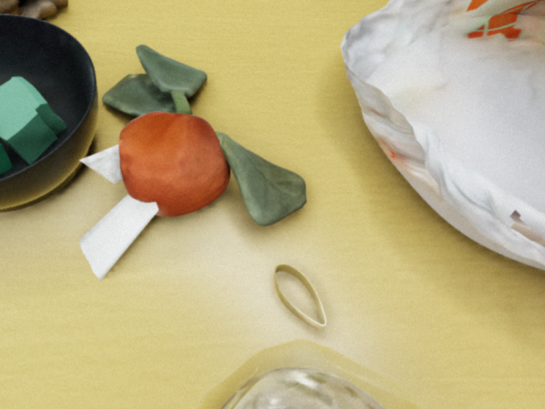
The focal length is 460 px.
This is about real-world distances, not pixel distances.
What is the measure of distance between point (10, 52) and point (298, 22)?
273 mm

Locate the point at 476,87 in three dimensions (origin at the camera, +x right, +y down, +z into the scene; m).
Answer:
(0.193, -0.110, 0.443)

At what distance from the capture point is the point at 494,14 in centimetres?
49.2

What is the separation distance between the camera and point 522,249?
0.291m

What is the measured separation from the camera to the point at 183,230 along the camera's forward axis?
1.142 feet

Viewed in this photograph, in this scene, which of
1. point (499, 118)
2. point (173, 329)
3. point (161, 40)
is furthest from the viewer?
point (161, 40)

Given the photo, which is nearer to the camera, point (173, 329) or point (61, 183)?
point (173, 329)

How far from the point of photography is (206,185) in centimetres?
32.1

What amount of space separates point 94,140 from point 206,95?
10.7 cm

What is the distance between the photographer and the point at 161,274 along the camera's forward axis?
0.329 m

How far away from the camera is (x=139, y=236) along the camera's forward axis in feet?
1.126

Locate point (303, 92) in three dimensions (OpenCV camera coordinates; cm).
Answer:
(2.8, -10.4, 43.3)

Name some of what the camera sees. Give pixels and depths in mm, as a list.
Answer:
- loose rubber band [298,314]: 311 mm
- plush vegetable [184,170]: 306 mm
- green notched block [25,104]: 349 mm

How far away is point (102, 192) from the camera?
1.186ft

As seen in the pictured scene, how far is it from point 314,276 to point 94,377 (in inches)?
6.33

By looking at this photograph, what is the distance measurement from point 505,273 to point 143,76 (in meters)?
0.344

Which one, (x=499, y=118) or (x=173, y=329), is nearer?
(x=173, y=329)

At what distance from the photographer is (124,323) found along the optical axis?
308mm
